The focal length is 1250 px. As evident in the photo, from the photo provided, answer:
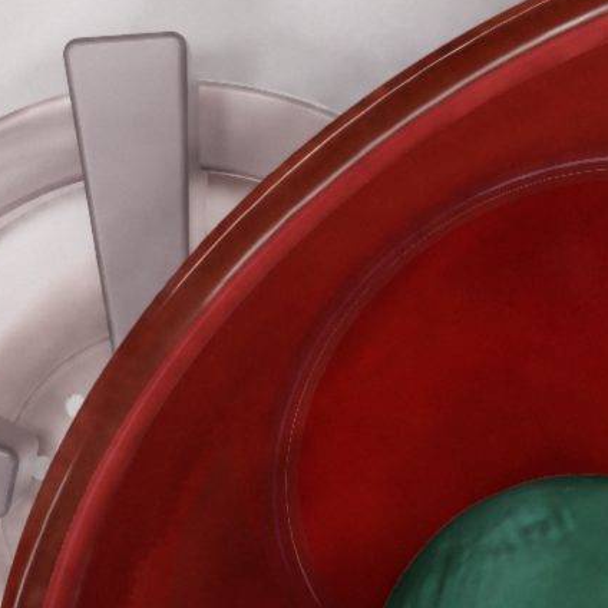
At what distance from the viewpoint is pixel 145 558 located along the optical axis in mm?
142

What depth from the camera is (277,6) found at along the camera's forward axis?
196 millimetres

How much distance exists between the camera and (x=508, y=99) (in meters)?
0.133

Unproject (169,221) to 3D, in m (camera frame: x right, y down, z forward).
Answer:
(-0.019, -0.012, 0.176)

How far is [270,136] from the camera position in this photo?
18.7 cm

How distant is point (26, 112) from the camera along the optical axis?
18.8 cm

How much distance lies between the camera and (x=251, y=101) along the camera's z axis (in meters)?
0.187

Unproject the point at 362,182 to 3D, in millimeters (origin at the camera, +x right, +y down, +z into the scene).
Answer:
(5, -10, 98)

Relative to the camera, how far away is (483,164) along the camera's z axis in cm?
14.8

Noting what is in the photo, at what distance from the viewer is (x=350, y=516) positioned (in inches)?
6.76

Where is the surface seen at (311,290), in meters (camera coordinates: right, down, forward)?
(0.001, -0.002, 0.149)

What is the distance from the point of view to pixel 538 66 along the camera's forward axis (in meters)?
0.097
